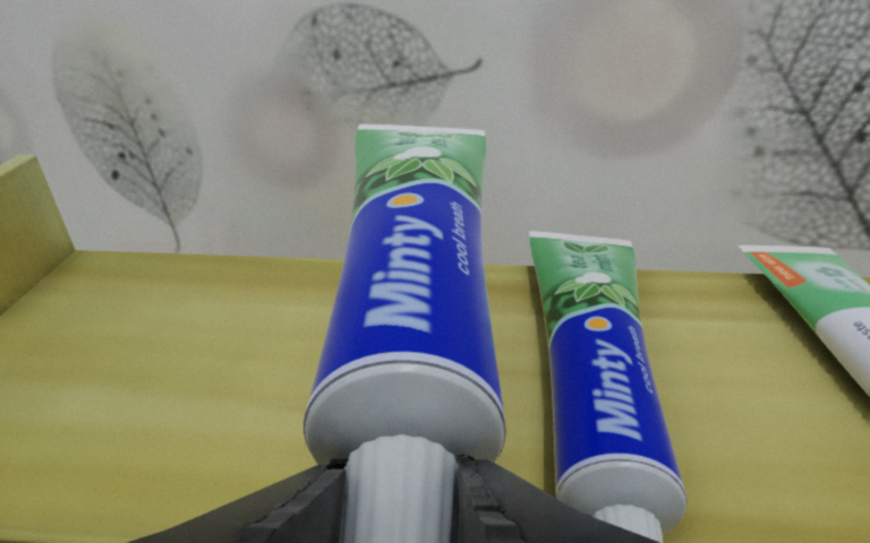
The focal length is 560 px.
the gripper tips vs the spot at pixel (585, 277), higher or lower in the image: Lower.
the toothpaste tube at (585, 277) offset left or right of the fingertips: Right by 64mm.
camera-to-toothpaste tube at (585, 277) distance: 218mm.
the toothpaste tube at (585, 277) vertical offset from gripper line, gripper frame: Up by 2mm.
